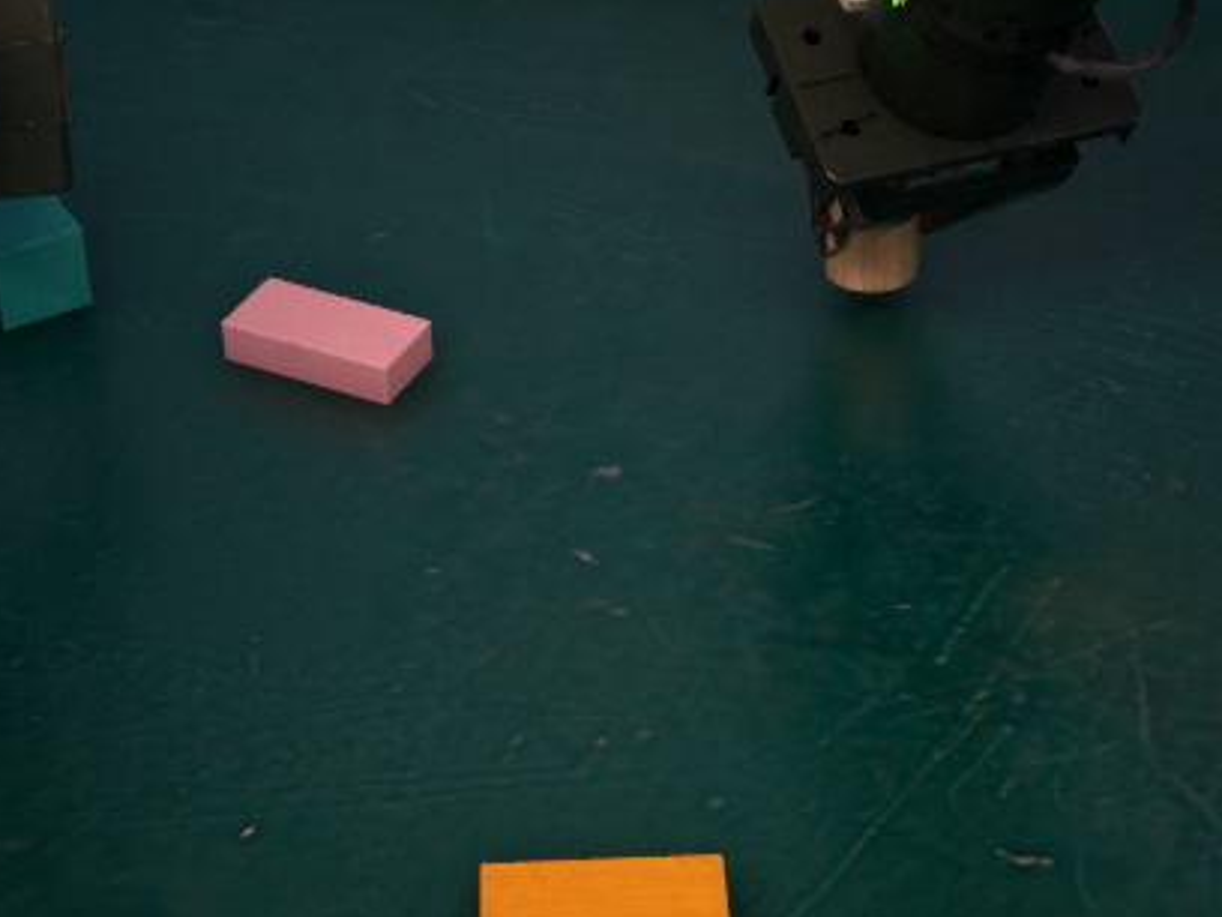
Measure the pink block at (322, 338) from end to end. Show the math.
True size ≈ 6.1 cm
Opposite edges: (230, 314), (422, 366)
Size in pixels = √((422 − 230)² + (366 − 314)²) = 199 px
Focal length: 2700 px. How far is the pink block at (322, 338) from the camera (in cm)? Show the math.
Distance from the camera = focal length × true size ÷ size in pixels = 2700 × 6.1 ÷ 199 = 82.8 cm
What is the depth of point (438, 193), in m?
0.914
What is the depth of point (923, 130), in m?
0.755
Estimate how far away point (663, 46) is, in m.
0.998
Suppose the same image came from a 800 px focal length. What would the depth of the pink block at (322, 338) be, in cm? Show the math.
Distance from the camera = focal length × true size ÷ size in pixels = 800 × 6.1 ÷ 199 = 24.5 cm
